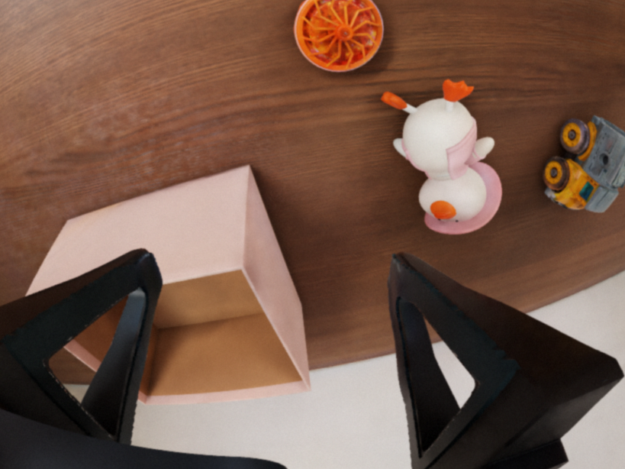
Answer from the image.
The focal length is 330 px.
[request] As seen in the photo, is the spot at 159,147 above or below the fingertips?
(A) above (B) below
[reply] A
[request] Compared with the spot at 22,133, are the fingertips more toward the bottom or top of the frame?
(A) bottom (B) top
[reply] A
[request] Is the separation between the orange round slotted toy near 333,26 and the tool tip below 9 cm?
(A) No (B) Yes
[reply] A
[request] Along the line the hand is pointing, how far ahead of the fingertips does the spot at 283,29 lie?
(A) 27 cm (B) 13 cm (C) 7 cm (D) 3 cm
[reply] B
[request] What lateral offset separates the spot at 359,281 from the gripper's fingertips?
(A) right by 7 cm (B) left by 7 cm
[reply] A
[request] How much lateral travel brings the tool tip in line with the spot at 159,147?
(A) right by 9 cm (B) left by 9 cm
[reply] B
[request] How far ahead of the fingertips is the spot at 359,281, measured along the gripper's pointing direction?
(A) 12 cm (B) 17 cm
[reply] B
